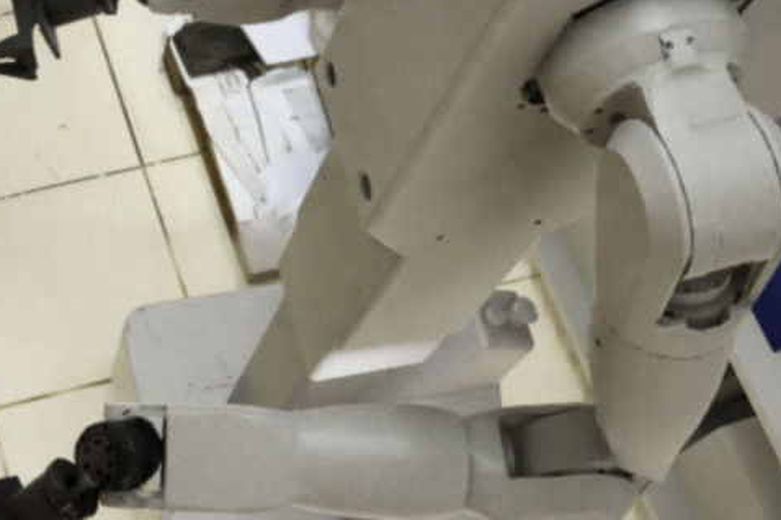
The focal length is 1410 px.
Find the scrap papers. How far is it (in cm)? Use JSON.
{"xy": [272, 118], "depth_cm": 261.4}
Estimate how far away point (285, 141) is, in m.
2.594
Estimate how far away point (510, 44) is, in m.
1.032
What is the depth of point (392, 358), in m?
1.703
